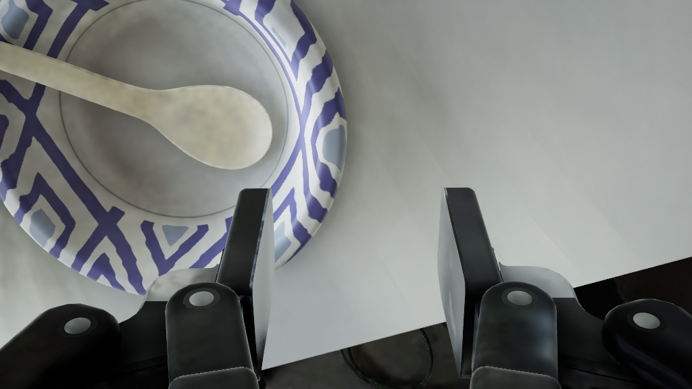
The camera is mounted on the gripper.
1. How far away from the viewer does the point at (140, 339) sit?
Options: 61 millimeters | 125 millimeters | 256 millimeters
125 millimeters
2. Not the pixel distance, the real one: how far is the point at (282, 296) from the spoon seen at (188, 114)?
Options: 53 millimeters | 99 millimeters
99 millimeters
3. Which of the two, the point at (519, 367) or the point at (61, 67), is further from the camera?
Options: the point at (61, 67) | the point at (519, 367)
the point at (61, 67)
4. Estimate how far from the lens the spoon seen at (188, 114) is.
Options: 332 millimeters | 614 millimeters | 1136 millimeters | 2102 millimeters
332 millimeters
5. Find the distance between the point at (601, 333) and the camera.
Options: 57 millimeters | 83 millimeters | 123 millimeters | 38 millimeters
123 millimeters
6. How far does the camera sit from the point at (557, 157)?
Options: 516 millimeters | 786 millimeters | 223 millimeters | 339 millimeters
339 millimeters
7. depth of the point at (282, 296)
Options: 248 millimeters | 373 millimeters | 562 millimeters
373 millimeters
